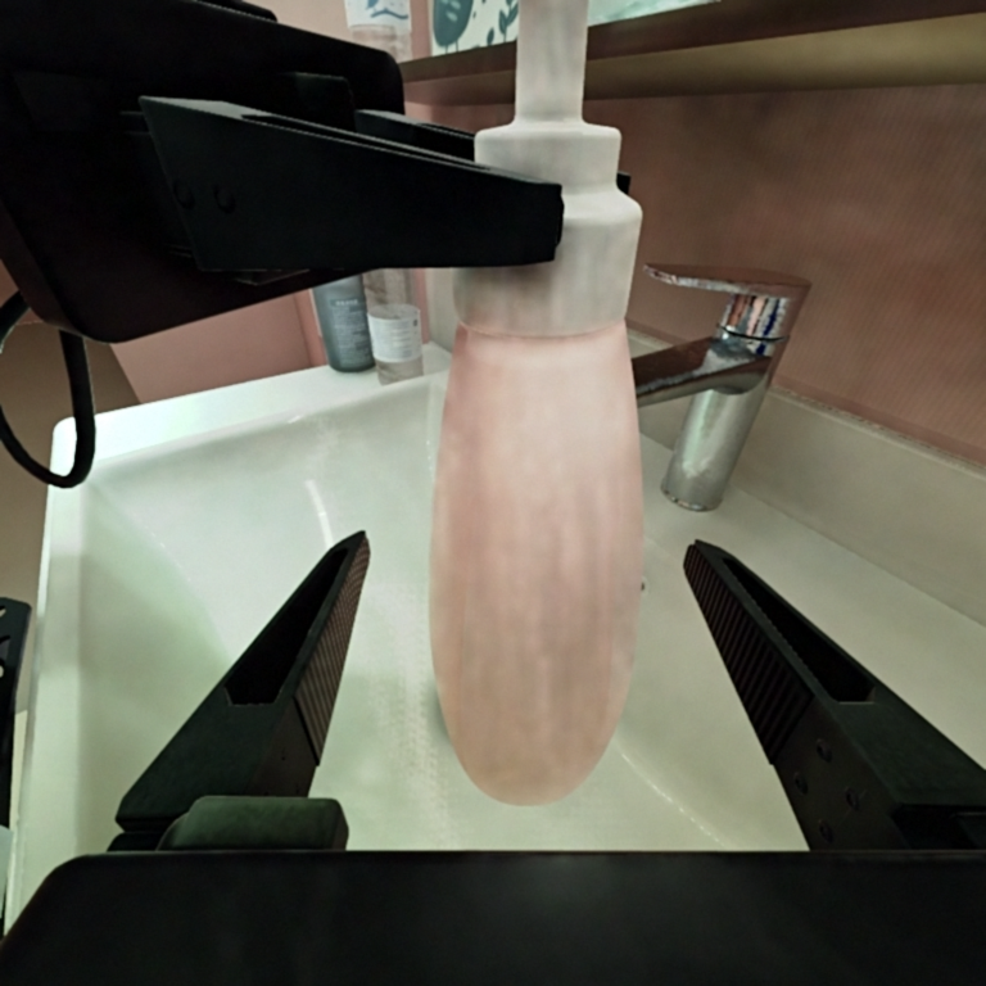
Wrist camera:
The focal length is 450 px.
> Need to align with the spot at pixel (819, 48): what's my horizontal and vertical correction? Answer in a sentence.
It needs 5.1 in to the right and 5.5 in up.
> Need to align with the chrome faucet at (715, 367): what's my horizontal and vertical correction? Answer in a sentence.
It needs 4.2 in to the right and 0.4 in up.
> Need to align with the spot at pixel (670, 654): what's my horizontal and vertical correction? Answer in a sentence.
It needs 4.1 in to the right and 6.4 in down.
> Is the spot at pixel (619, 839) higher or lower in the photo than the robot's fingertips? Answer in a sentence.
In the photo, the spot at pixel (619, 839) appears lower than the robot's fingertips.
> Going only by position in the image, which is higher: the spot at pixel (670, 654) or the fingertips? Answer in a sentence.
In the image, the fingertips appear higher than the spot at pixel (670, 654).
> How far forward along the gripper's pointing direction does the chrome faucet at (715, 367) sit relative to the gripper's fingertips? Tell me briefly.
About 5.5 in, forward only.
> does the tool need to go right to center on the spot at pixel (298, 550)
No
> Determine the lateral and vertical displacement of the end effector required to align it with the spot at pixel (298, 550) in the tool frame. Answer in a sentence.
To line the gripper up with the spot at pixel (298, 550) in its own frame, it should move 7.1 in to the left and 6.8 in down.
